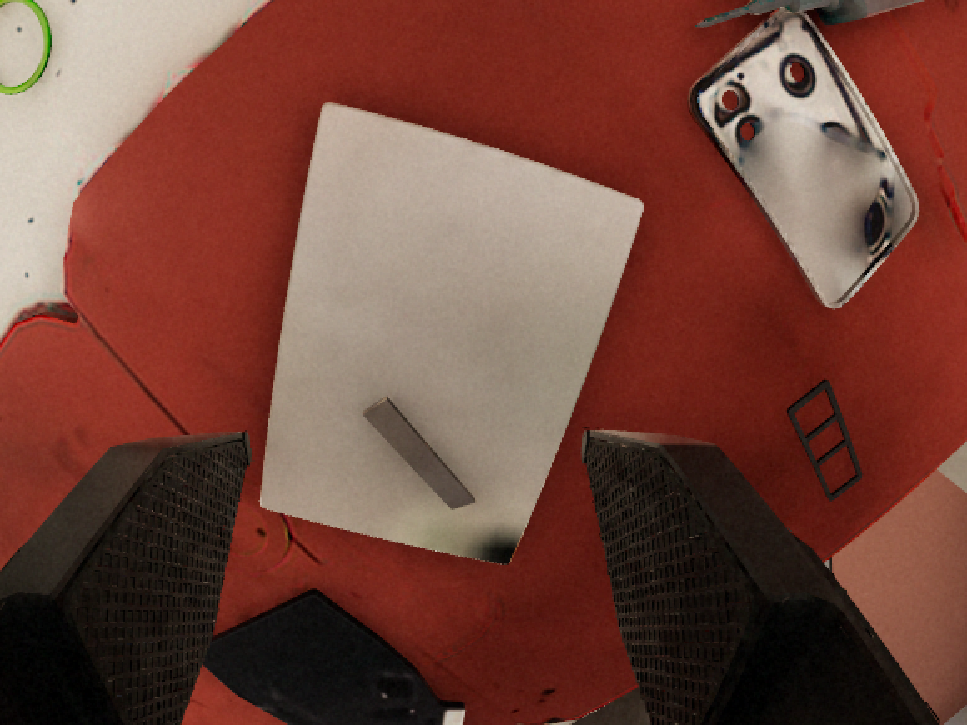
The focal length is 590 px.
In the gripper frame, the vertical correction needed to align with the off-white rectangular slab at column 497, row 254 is 2.5 centimetres up.
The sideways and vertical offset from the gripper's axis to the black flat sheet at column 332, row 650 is 2.5 centimetres left and 8.1 centimetres down.
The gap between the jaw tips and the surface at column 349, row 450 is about 3.7 centimetres.
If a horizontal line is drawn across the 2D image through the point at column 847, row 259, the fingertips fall below it.
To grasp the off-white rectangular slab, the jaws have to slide right.
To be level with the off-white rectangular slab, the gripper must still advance 2.9 centimetres.
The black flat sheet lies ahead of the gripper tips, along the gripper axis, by 3.1 centimetres.
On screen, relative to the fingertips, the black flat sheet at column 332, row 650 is lower.
